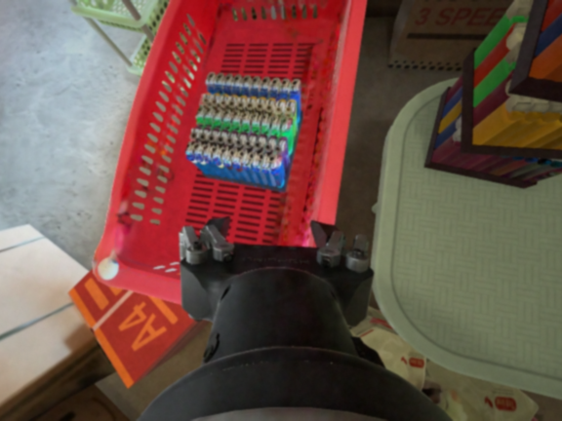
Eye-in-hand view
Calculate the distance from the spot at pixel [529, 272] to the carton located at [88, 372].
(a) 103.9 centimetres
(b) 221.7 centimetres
a
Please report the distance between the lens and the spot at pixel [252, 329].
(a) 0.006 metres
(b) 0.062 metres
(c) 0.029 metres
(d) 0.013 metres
b
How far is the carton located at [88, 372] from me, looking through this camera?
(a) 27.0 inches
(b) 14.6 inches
a
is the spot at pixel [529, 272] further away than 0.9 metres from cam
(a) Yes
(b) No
b
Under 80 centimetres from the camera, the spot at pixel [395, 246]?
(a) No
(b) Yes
b
